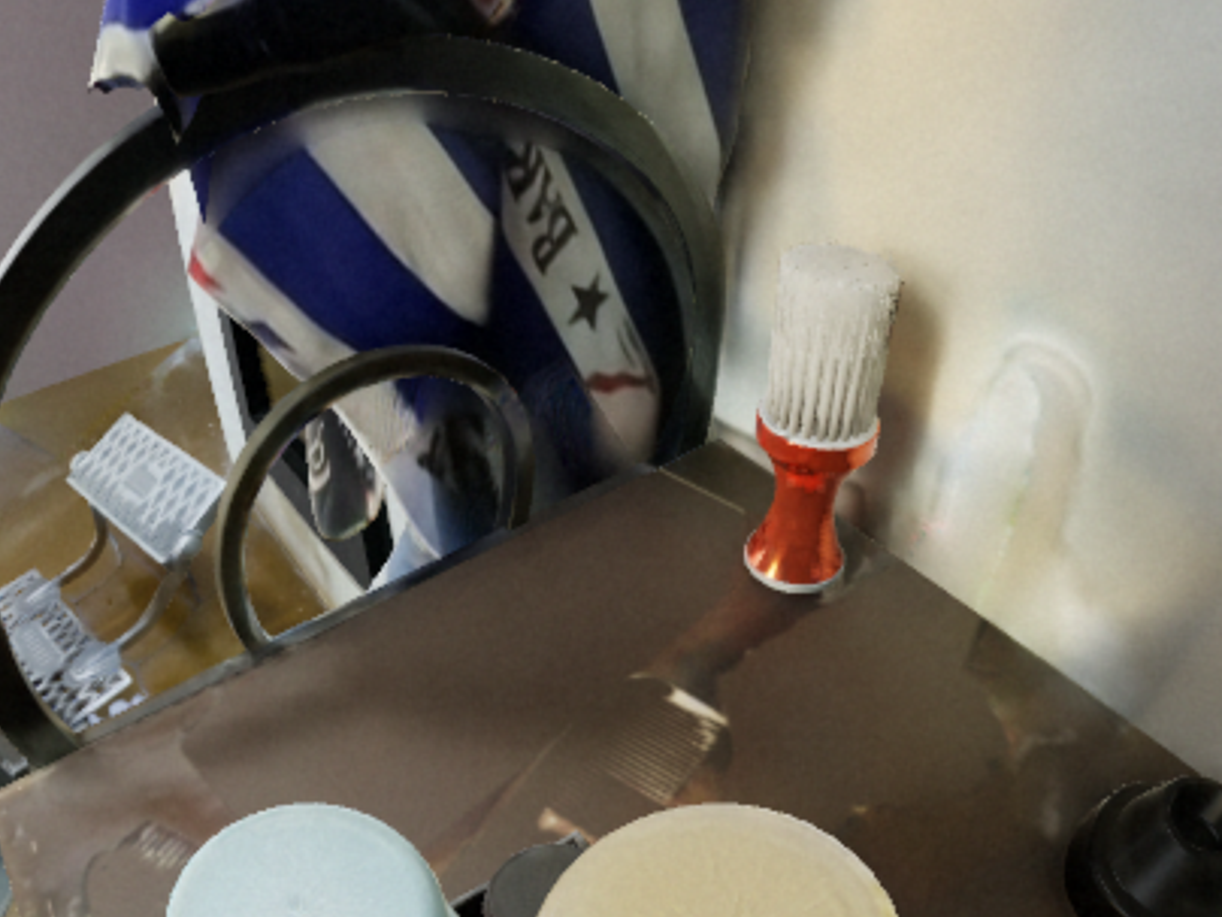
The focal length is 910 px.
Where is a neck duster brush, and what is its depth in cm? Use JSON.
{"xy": [839, 416], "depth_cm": 35.5}
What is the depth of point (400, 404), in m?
0.406
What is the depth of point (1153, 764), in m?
0.325
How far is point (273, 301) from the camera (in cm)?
33.9
